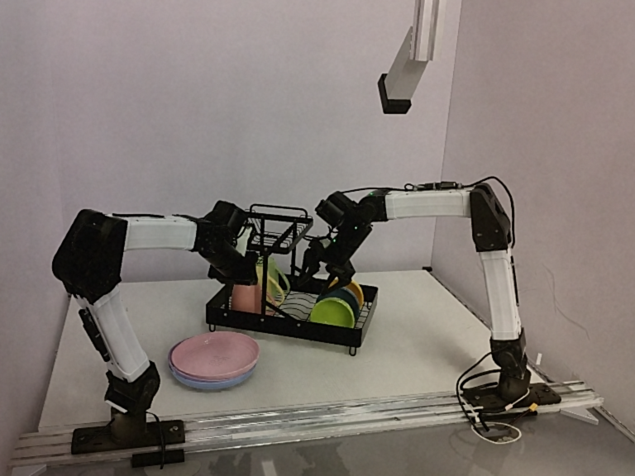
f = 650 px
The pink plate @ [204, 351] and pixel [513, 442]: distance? Around 0.7 metres.
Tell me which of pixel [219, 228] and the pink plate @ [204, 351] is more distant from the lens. I think the pink plate @ [204, 351].
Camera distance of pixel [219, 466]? Roughly 1.2 metres from the viewpoint.
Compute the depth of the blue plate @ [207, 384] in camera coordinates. The blue plate @ [207, 384] sits about 1.4 metres away.
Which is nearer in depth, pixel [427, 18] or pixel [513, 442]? Pixel [427, 18], it seems.
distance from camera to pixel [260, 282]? Its depth is about 1.7 metres.
